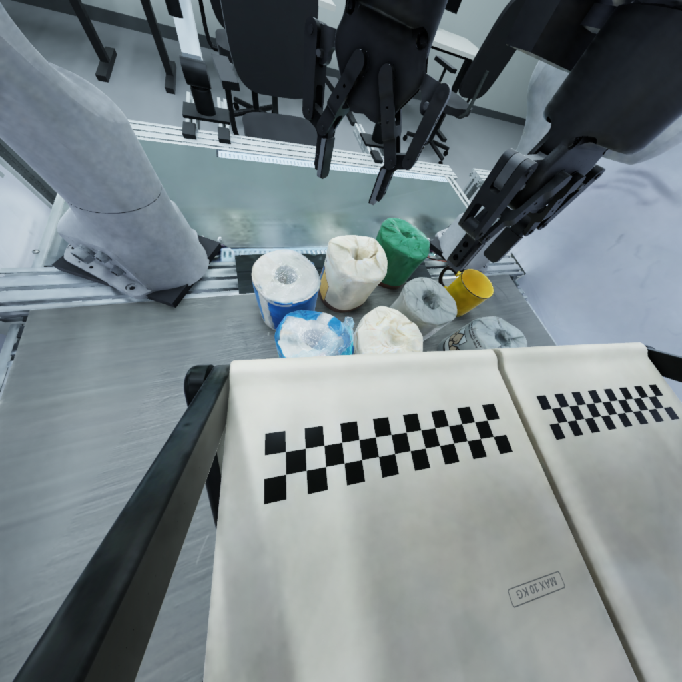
Input: Who's farther from the camera here, the surface at (241, 3) or the surface at (581, 15)?
Output: The surface at (241, 3).
Input: Based on this photo, what's the distance between the surface at (582, 92) and the surface at (581, 15)?
Output: ~2.3 inches.
Input: From where the camera stands, is the surface at (656, 363) or the surface at (460, 405) closer?
Output: The surface at (460, 405).
Input: depth from camera for the surface at (582, 92)
Output: ~5.2 inches.
Input: Given the surface at (602, 128) and the surface at (32, 110), return the one farther from the camera.
Output: The surface at (32, 110).
Input: Now find how far the surface at (460, 405) is from the surface at (602, 128).
Output: ~8.2 inches.
Input: From the surface at (241, 3), how far is the surface at (32, 110)?
Output: ~61.6 inches.
